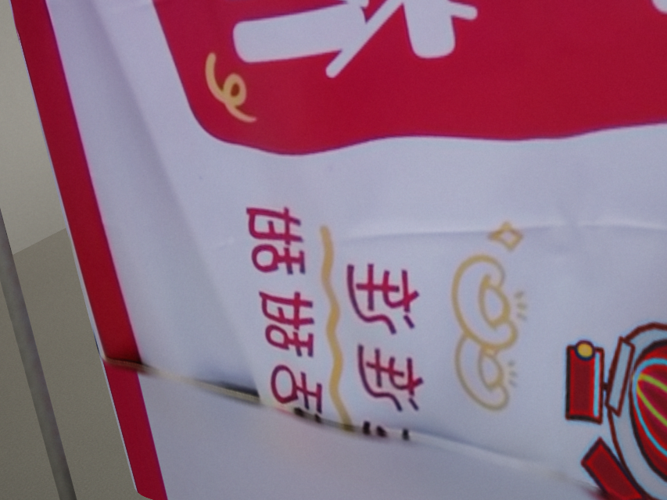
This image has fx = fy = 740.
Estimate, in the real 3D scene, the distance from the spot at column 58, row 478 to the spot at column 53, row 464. 22 mm
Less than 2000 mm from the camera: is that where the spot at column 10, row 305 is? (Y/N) Y
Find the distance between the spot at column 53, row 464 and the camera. 948 mm
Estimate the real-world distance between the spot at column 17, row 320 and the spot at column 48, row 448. 181 mm
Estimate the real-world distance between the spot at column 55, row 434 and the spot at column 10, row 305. 185 mm
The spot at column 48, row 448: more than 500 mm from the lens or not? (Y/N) Y
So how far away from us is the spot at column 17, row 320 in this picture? 872 mm
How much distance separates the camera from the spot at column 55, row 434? 937 mm
